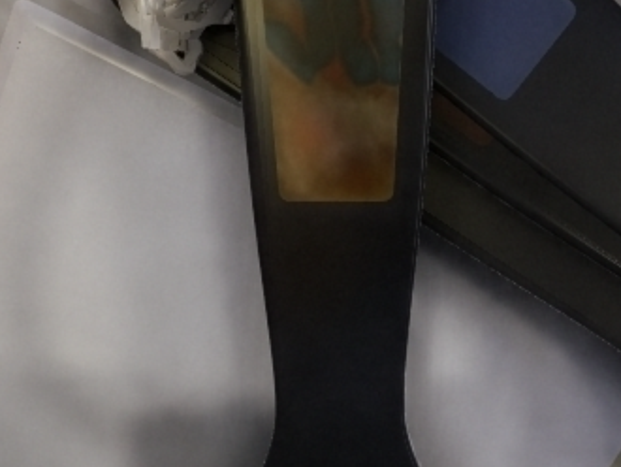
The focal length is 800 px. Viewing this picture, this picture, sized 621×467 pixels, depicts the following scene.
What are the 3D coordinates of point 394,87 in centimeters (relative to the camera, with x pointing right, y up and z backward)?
(1.0, 1.6, -9.3)

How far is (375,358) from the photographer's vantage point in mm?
99

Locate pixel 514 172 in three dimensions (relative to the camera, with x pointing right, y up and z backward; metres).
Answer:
(0.025, 0.007, -0.099)

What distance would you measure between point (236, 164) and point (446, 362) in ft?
0.139

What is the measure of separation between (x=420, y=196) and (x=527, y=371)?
39 millimetres

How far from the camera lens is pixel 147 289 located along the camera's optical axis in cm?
11.9

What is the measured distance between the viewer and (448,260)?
115mm

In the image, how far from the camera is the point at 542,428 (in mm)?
119

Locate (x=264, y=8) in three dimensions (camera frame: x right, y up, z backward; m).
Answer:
(-0.005, 0.024, -0.093)

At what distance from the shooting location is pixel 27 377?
12.3 cm

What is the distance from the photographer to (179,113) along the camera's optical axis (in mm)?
114

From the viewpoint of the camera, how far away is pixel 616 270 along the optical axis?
9.9 centimetres

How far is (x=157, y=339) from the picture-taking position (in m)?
0.121

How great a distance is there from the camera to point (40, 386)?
123mm
